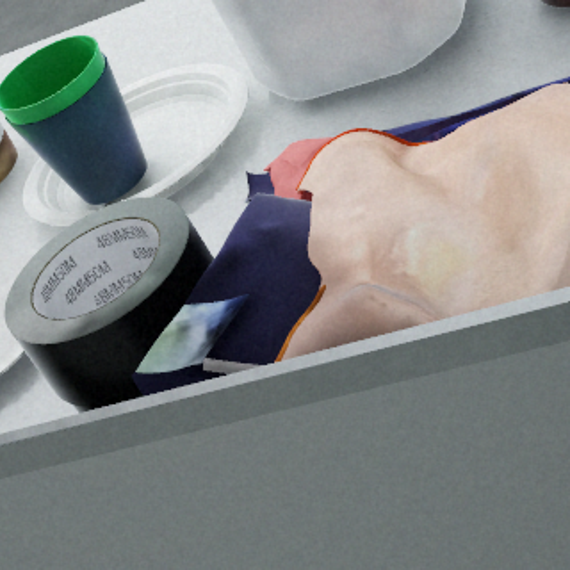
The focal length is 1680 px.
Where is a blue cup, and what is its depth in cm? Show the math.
Pixel: (102, 170)
Edge pixels: (50, 166), (129, 112)
Size in pixels = sqrt((129 - 50)^2 + (166 - 112)^2) = 96 px
Real size ≈ 6.4 cm
Depth = focal length * real size / size in pixels = 1680 * 6.4 / 96 = 112.0 cm
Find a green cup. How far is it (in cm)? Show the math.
Pixel: (34, 75)
Edge pixels: (2, 112), (99, 47)
Size in pixels = sqrt((99 - 2)^2 + (112 - 47)^2) = 117 px
Real size ≈ 7.6 cm
Depth = focal length * real size / size in pixels = 1680 * 7.6 / 117 = 109.1 cm
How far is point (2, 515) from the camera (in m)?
0.794
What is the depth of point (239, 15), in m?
1.072
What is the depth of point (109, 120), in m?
1.104
